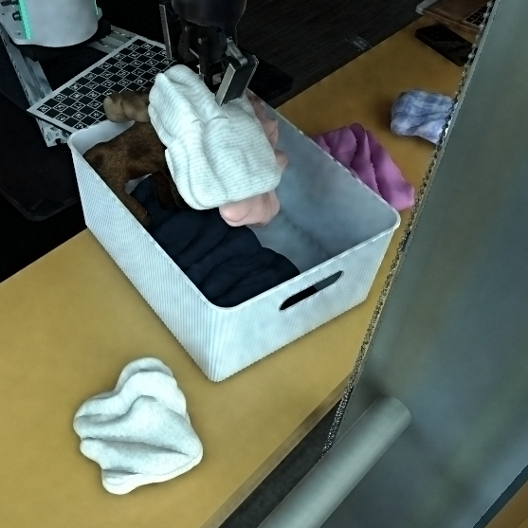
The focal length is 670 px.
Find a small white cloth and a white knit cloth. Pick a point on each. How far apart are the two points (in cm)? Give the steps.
Small white cloth: pixel (153, 437), depth ≈ 76.2 cm
White knit cloth: pixel (223, 136), depth ≈ 73.7 cm
Difference across the image ≈ 34.7 cm
Depth difference = 76.2 - 73.7 = 2.5 cm
Total distance = √(difference across the image² + depth difference²) = √(34.7² + 2.5²) = 34.8 cm
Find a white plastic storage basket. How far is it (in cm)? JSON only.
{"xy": [346, 256], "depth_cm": 80.8}
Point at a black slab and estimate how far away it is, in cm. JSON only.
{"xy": [457, 47], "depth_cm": 139.5}
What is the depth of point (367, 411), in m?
0.64
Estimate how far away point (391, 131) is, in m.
1.22
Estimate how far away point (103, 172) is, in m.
0.91
